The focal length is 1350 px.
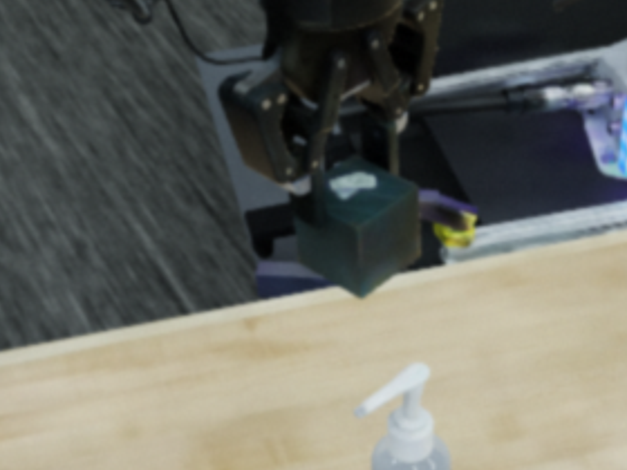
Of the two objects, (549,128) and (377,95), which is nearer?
(377,95)

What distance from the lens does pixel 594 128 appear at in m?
1.325

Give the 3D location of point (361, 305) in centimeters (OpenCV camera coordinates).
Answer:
(3.9, 5.8, 110.4)

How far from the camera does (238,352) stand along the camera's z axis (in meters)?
1.069

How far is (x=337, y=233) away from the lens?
728mm

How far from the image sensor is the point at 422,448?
76.0 cm

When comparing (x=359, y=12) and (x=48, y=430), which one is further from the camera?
(x=48, y=430)

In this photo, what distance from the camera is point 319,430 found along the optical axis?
100.1 centimetres

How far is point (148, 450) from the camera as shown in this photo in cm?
99.4

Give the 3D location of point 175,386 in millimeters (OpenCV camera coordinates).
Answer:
(-106, 116, 1044)

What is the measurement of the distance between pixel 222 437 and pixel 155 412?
5.9 centimetres

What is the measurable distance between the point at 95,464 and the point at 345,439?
18.3 centimetres

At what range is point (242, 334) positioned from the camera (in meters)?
1.084

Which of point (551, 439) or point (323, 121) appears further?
point (551, 439)

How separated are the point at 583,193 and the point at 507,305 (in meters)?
0.208

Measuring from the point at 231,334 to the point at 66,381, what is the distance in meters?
0.134

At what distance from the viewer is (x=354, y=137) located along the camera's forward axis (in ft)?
4.509

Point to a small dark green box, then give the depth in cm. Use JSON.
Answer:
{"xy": [366, 249], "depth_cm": 72.7}
